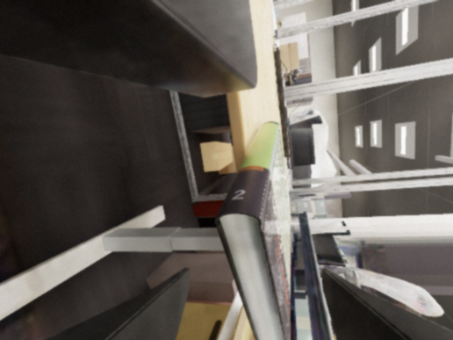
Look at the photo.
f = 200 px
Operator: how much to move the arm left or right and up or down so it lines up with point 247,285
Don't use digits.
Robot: seven millimetres left and twenty-six millimetres down
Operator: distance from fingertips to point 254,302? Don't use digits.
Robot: eighty-one millimetres
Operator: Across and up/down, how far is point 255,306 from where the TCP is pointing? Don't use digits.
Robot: zero millimetres left and forty-nine millimetres down
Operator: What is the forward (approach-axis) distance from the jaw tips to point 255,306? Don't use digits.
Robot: seventy millimetres
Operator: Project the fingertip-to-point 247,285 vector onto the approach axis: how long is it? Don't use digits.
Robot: fifty-five millimetres
